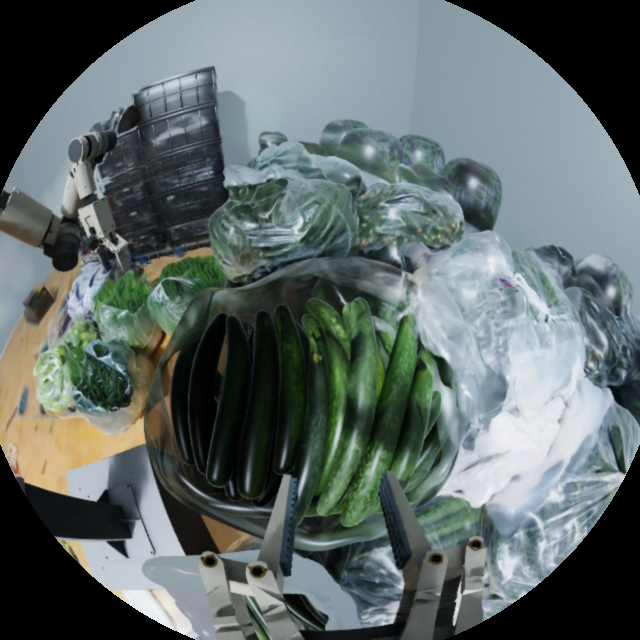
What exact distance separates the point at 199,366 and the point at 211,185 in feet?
5.61

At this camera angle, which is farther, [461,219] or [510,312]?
[461,219]

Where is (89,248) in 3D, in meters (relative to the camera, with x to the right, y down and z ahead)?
(-0.489, -0.152, 0.314)

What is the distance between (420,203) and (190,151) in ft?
5.23

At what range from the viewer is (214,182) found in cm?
145.7

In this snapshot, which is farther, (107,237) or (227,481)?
(107,237)

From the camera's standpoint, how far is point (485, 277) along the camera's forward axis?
342 millimetres

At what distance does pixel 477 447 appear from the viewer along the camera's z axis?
290 millimetres

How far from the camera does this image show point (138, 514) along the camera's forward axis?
394 mm

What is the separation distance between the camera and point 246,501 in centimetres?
25.7

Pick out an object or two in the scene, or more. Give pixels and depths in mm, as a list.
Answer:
- green cucumber (360,398): 266 mm
- clear plastic bag (485,291): 333 mm

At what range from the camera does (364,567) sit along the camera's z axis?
25.6 cm

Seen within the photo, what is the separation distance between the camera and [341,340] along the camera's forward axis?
1.110ft

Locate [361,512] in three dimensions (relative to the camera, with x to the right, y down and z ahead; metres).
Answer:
(0.054, 0.250, 0.233)

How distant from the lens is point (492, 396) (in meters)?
0.26

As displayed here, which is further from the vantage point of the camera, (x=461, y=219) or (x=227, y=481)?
(x=461, y=219)

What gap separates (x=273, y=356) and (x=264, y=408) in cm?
7.8

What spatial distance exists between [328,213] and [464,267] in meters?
0.42
